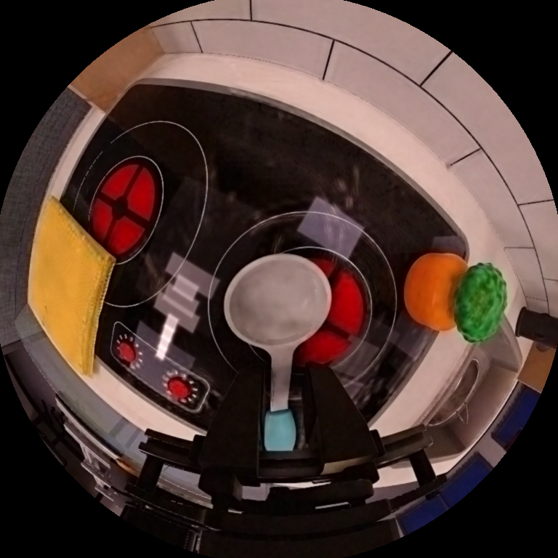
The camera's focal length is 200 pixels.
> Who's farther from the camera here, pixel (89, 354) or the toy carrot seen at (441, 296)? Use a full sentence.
Between pixel (89, 354) and the toy carrot seen at (441, 296), the one lying at greater depth is pixel (89, 354).
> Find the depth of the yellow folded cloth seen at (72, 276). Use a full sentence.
The distance from the camera to the yellow folded cloth seen at (72, 276) is 70 mm.
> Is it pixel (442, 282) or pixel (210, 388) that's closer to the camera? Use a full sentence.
When pixel (442, 282) and pixel (210, 388) are compared by distance to the camera, the closer is pixel (442, 282).
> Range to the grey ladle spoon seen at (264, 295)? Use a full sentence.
The range from the camera to the grey ladle spoon seen at (264, 295) is 77 mm.
